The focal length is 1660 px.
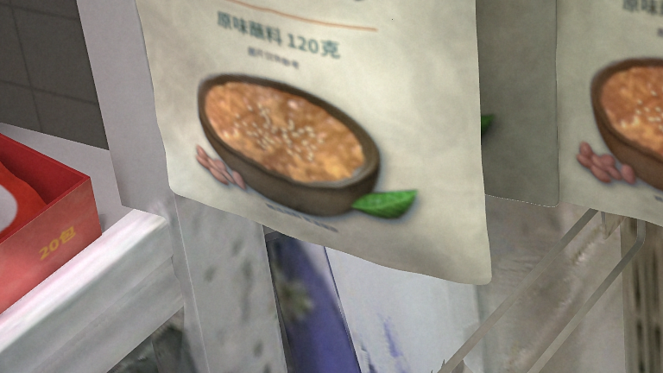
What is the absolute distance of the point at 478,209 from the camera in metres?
0.559

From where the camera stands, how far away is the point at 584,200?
61.4 centimetres

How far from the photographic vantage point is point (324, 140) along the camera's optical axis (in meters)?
0.563

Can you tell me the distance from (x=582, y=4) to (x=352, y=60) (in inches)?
3.27

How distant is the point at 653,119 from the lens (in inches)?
22.24

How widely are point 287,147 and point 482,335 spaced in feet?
0.565

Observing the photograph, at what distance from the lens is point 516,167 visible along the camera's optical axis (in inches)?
24.21

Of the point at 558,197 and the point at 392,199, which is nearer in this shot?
the point at 392,199

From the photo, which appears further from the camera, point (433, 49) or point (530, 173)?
point (530, 173)

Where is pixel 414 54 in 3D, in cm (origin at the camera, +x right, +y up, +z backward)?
(2.7, 4.2, -53.3)

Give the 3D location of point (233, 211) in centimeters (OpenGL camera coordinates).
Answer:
(-3.7, -1.0, -63.1)

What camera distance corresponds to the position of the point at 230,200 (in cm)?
62.7

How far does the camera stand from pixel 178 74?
0.604 metres

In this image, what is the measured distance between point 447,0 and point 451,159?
0.188ft

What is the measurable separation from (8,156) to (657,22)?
0.426 meters

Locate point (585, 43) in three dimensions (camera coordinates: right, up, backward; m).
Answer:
(0.087, 0.049, -0.568)

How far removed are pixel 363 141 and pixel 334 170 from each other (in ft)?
0.061

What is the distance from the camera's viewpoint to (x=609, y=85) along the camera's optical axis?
0.570m

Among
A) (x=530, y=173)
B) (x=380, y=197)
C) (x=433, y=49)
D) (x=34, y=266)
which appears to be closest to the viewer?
(x=433, y=49)

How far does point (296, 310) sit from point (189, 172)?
15.15 inches

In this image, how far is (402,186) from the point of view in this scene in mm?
559

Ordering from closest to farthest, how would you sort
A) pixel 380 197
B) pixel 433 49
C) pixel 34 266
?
pixel 433 49 < pixel 380 197 < pixel 34 266
